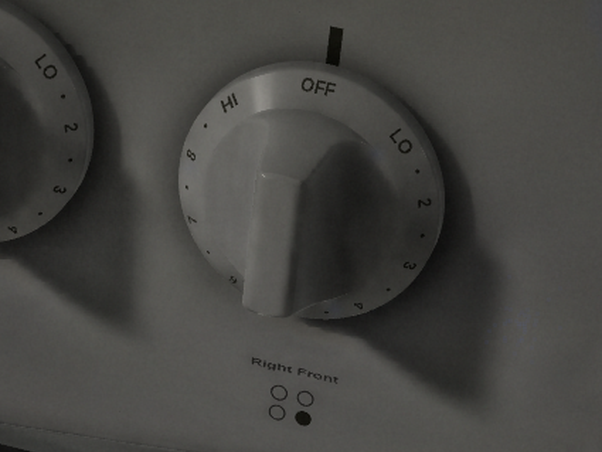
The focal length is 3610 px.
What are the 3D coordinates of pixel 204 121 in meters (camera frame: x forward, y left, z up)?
(0.722, 0.019, 0.021)

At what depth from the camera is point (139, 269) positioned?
2.456 ft

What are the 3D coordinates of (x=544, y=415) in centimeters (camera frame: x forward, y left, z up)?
(73.7, -5.0, -3.9)

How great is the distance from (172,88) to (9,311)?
66 mm

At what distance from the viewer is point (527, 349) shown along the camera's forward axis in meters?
0.731

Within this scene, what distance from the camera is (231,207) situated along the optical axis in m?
0.724

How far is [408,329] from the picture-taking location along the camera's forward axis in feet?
2.418

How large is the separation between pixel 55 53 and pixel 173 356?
0.072 metres

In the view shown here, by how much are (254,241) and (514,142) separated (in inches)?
2.21

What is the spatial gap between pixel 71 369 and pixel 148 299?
0.026m

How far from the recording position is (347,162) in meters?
0.710

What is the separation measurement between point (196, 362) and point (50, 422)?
3.8 cm

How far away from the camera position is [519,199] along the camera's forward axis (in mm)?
718

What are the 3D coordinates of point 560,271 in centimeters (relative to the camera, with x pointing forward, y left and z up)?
(72.2, -5.2, -0.9)

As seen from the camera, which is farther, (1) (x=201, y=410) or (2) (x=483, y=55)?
(1) (x=201, y=410)

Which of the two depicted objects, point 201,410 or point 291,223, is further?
point 201,410

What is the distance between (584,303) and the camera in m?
0.723

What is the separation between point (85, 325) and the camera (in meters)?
0.758

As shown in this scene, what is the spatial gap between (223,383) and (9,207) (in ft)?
0.194

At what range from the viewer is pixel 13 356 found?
0.767 m
